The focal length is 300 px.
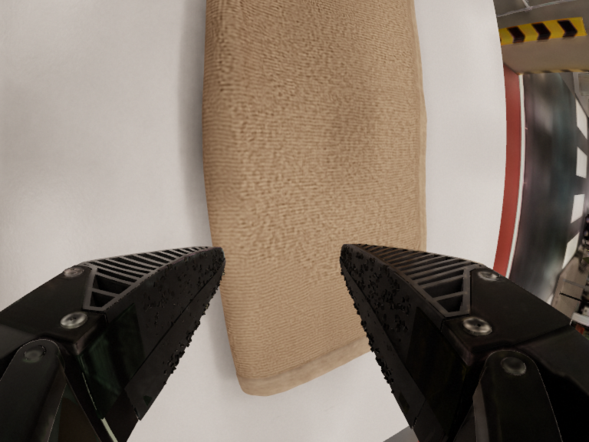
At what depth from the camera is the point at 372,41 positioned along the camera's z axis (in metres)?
0.173

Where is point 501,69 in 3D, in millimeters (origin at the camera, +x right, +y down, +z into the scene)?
(262, -192, 276)

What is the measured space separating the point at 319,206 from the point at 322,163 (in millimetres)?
25

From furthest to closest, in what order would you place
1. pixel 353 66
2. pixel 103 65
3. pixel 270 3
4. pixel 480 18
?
pixel 480 18
pixel 353 66
pixel 270 3
pixel 103 65

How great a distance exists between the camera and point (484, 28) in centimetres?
25.0

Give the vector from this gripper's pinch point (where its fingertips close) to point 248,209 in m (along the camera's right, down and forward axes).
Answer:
(-0.019, -0.020, 0.035)

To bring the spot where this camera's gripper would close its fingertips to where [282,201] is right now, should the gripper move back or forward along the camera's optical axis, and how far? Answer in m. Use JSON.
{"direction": "forward", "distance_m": 0.048}

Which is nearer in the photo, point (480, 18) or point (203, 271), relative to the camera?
point (203, 271)

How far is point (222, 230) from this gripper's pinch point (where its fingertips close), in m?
0.045

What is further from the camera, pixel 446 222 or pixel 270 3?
pixel 446 222

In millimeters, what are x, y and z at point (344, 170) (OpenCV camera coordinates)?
(31, -31, 181)

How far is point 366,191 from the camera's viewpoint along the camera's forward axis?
19.1cm

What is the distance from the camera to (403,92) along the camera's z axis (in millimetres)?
186

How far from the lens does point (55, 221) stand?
11.8cm

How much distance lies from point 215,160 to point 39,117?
10.0 cm

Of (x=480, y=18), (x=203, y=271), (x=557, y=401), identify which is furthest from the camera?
(x=480, y=18)

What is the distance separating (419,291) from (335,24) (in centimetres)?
17.5

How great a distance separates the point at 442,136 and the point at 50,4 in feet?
1.001

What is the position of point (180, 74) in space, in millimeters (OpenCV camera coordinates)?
(-60, -77, 135)

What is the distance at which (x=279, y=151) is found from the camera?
15.6 centimetres

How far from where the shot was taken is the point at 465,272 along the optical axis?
61 mm

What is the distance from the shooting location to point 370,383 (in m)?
0.256

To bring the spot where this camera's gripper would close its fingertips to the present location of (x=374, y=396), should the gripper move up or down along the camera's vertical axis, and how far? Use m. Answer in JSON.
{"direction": "down", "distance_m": 0.170}

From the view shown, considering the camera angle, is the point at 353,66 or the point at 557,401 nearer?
the point at 557,401

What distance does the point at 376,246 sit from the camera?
0.304 feet

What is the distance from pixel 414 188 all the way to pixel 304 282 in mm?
111

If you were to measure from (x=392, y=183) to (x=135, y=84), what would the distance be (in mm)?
173
